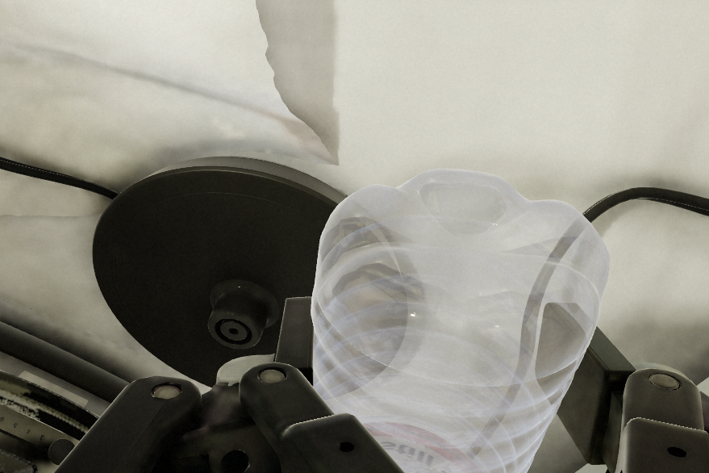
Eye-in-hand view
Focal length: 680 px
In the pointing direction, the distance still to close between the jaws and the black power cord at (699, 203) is 7.5 centimeters.
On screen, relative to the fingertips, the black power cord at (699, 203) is higher.
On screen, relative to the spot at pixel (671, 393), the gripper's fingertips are higher.
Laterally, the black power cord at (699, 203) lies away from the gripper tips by 10.7 centimeters right.
